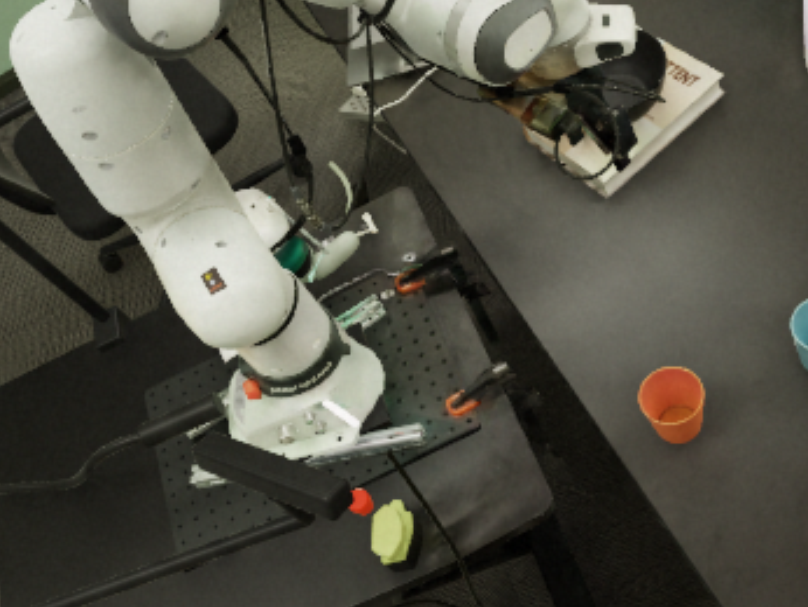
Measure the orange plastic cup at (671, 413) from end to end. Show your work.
Real span ≈ 9.3 cm
Opposite edges: (671, 367), (671, 442)
Span in pixels = 442 − 367 = 75 px
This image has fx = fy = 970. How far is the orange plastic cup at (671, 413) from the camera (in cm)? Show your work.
Depth = focal length × real span ÷ span in pixels = 970 × 9.3 ÷ 75 = 120.3 cm
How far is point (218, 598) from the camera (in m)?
1.25
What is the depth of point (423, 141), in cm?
157.1
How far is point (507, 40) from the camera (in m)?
1.00
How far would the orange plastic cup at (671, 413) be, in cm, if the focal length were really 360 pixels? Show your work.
Depth = focal length × real span ÷ span in pixels = 360 × 9.3 ÷ 75 = 44.6 cm
